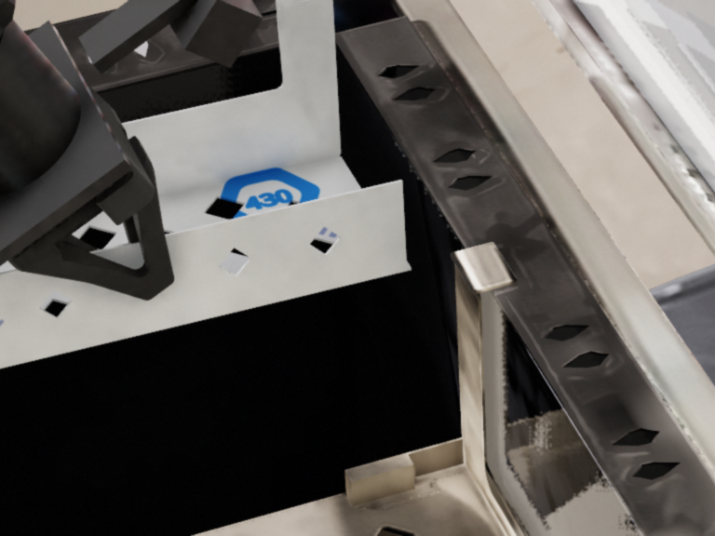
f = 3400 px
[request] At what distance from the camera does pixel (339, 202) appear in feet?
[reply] As far as I can tell, pixel (339, 202) is 4.6 ft from the camera.
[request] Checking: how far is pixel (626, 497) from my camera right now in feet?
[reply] The image puts pixel (626, 497) at a depth of 4.2 ft.
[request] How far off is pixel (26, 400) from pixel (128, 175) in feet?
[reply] A straight line from pixel (128, 175) to pixel (26, 400) would be 1.0 ft long.
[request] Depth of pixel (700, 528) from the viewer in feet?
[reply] Pixel (700, 528) lies at roughly 4.1 ft from the camera.
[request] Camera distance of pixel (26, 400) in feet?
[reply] The camera depth at pixel (26, 400) is 5.2 ft.
